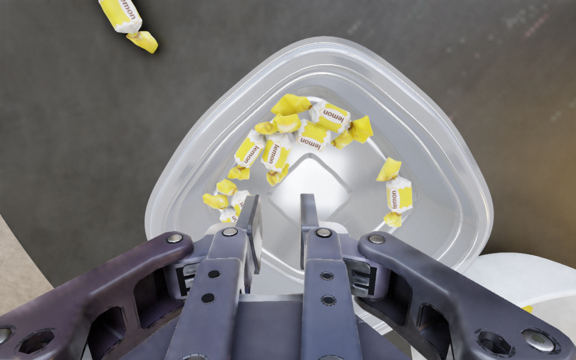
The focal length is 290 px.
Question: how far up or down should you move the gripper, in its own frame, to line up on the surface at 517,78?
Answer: Up 6.7 centimeters

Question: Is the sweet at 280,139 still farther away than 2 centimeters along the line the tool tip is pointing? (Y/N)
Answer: Y

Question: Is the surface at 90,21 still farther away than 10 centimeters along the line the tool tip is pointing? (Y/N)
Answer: N

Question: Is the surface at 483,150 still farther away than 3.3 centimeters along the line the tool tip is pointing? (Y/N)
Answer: Y

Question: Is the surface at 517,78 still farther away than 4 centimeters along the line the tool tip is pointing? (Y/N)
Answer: Y

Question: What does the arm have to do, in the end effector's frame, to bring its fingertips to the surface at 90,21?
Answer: Left 11.4 centimeters / up 9.9 centimeters / forward 5.7 centimeters

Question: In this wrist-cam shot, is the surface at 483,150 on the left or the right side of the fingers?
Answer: Right

